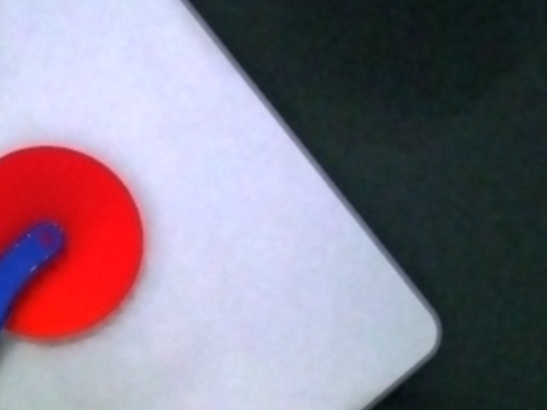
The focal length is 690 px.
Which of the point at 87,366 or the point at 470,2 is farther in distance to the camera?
the point at 470,2

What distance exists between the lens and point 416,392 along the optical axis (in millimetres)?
243

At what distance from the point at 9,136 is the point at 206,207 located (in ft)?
0.222

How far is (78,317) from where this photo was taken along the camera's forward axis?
0.207 m

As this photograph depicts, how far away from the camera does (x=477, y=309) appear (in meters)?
0.250

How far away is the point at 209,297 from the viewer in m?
0.223

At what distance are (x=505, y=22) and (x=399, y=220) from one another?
0.080 meters

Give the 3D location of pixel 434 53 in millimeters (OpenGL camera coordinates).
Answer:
(55, 53, -254)

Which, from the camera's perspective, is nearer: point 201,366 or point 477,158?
point 201,366

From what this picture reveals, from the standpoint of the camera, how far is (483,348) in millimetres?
250

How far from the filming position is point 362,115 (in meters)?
0.247

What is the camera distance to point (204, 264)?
0.223 m

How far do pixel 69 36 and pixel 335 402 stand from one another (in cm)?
14.9

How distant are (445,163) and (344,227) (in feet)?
0.149

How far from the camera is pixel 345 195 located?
243 millimetres

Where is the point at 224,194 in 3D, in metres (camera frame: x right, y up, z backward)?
(-0.016, 0.003, -0.227)
